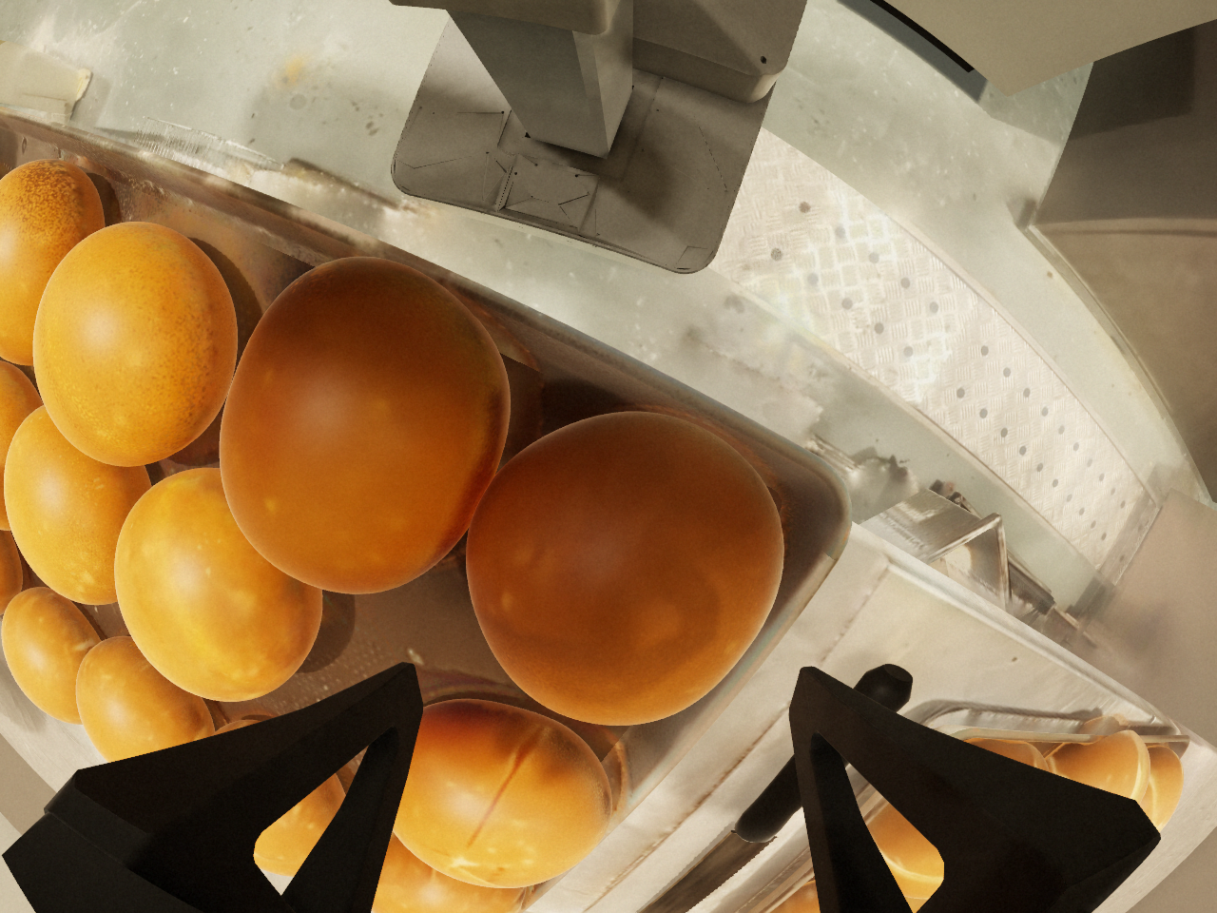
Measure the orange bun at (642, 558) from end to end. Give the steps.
Real size: about 8.8 cm
Edges: (485, 637), (770, 494)
Apparent size = sqrt((770 - 485)^2 + (637 - 494)^2) = 319 px
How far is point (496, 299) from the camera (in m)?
0.146
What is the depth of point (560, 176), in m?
0.676
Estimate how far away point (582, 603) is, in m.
0.125
